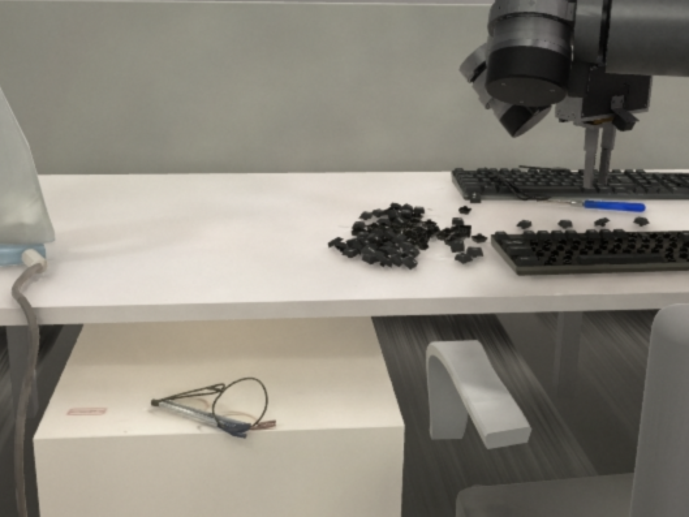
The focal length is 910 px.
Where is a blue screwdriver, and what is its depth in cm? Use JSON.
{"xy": [621, 205], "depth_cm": 144.1}
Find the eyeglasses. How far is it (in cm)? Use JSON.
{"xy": [229, 427], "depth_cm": 98.9}
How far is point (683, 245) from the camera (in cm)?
125.5
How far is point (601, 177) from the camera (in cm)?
136.1
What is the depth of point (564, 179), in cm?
155.9
